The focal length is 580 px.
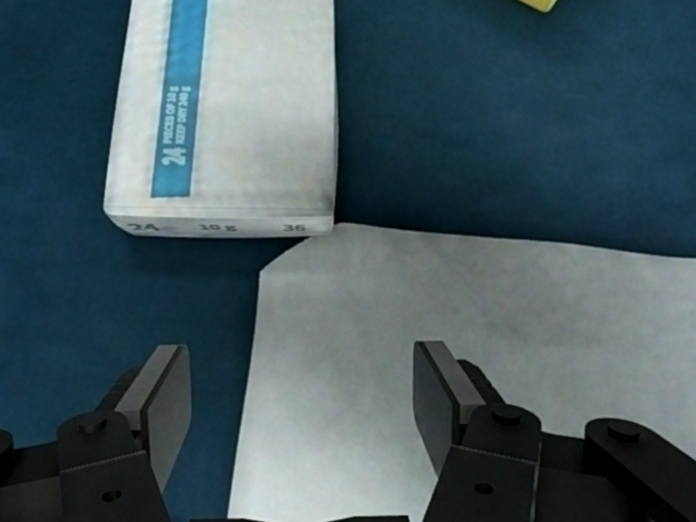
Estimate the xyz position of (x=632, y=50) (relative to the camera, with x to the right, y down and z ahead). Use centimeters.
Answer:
(15.1, -11.3, 31.2)

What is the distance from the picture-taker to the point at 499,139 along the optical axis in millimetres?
294

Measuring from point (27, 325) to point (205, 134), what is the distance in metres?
0.119

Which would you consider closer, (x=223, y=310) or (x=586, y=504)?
(x=586, y=504)

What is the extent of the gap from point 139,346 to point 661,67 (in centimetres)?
30.0

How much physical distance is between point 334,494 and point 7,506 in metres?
0.171

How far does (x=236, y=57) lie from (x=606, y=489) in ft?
0.726

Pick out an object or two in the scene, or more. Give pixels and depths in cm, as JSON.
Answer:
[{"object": "white box", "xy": [213, 42], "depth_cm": 25.5}]

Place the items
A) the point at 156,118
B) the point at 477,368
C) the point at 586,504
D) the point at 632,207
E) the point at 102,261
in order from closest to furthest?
the point at 586,504 < the point at 477,368 < the point at 156,118 < the point at 102,261 < the point at 632,207

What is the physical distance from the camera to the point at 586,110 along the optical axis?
0.988ft

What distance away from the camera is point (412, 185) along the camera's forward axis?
28.5cm

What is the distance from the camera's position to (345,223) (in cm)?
27.5

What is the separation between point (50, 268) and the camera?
26.2 cm

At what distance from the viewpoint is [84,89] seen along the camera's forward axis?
0.931 ft

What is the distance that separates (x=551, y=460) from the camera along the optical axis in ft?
0.347

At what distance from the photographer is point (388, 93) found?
296 millimetres

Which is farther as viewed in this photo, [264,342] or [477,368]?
[264,342]

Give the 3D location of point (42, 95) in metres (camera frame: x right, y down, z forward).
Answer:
(-0.158, -0.085, 0.281)
